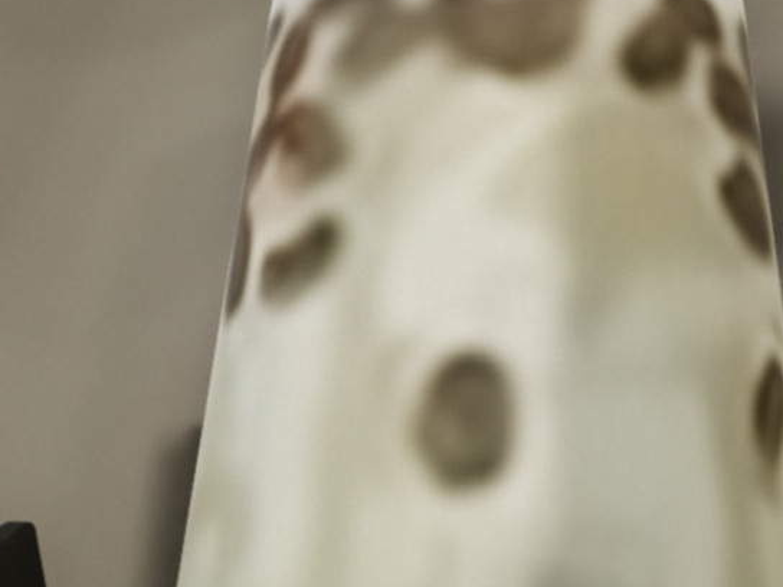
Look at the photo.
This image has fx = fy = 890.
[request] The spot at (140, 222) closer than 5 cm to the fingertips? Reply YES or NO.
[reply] NO
